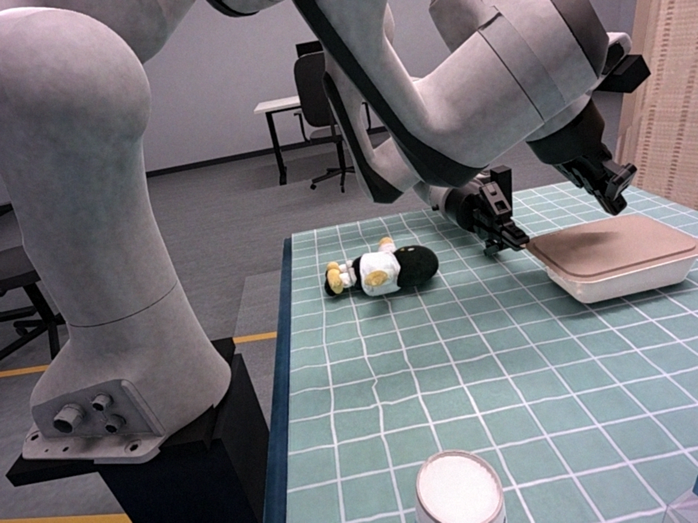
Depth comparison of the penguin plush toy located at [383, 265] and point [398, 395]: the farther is the penguin plush toy located at [383, 265].
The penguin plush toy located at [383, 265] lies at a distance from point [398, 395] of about twenty-one centimetres.
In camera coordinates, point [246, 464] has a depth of fifty centimetres.
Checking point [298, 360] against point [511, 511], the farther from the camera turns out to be point [298, 360].
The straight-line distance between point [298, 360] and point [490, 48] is forty centimetres.
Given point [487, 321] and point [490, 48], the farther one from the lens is point [487, 321].
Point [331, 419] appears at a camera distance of forty-three centimetres.
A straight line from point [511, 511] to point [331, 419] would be eighteen centimetres long.
